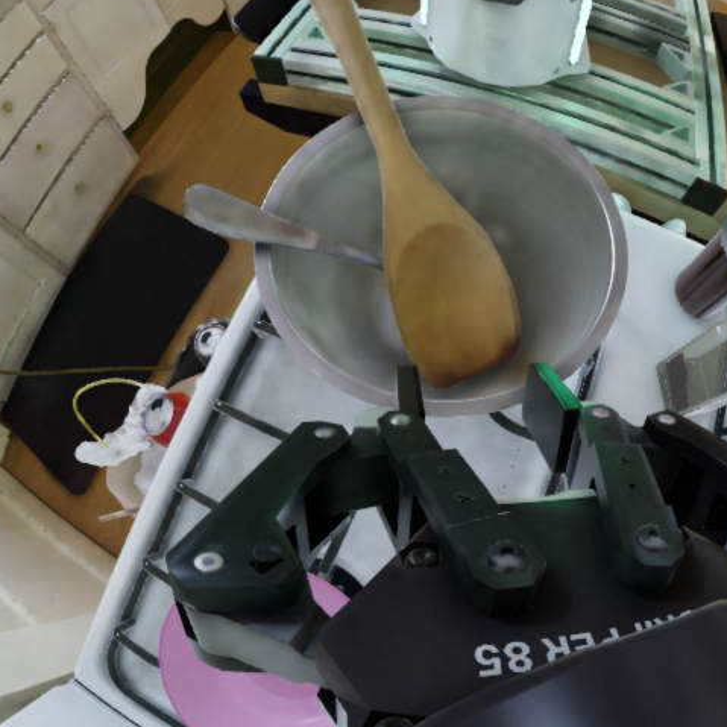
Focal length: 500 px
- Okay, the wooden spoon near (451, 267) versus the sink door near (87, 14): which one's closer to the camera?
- I'd say the wooden spoon.
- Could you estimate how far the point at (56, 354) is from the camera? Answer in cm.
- Roughly 138.0 cm.
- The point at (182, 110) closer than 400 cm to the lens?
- yes
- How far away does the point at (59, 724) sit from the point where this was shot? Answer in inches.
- Estimated at 9.1 in.
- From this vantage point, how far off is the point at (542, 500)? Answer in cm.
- 9.5 cm, roughly.
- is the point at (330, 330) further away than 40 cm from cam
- no
